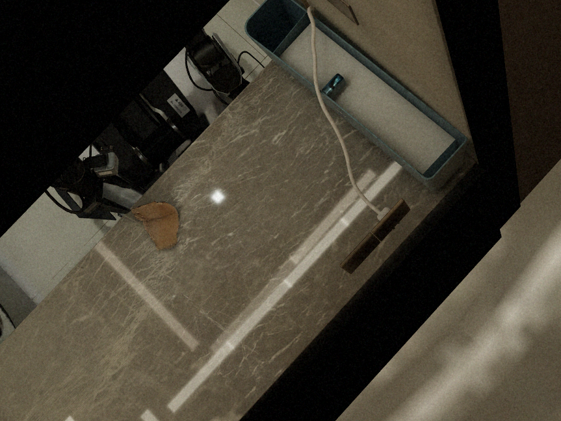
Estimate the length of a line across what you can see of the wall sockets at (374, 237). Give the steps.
Actual size ≈ 17.2 cm
Opposite edges: (344, 270), (406, 203)
Apparent size = √((406 - 344)² + (270 - 203)²) = 91 px
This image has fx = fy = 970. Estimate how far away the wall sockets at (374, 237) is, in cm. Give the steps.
Depth = focal length × actual size / apparent size = 970 × 17.2 / 91 = 183.3 cm
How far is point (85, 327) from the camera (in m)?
2.100
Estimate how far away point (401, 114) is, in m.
1.967
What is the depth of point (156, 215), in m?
2.127
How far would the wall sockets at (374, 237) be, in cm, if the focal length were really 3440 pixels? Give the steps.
Depth = focal length × actual size / apparent size = 3440 × 17.2 / 91 = 650.2 cm
